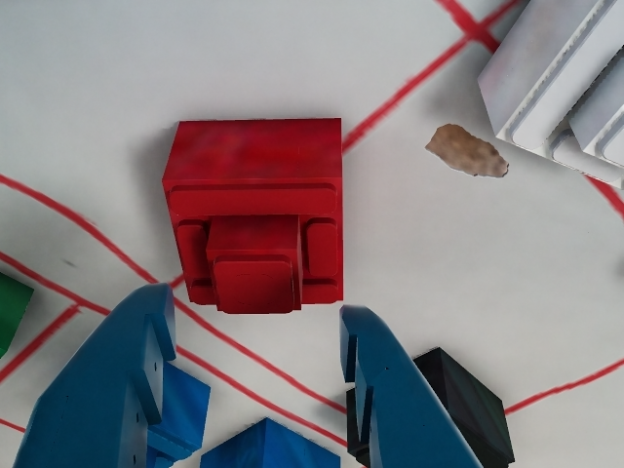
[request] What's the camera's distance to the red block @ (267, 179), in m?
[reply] I'd estimate 0.118 meters.
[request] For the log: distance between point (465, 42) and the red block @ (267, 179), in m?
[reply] My estimate is 0.043 meters.
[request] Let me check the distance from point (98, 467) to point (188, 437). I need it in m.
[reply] It's about 0.104 meters.
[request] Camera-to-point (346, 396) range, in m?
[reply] 0.192 meters from the camera.
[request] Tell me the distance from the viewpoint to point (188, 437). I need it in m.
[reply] Somewhere near 0.177 meters.
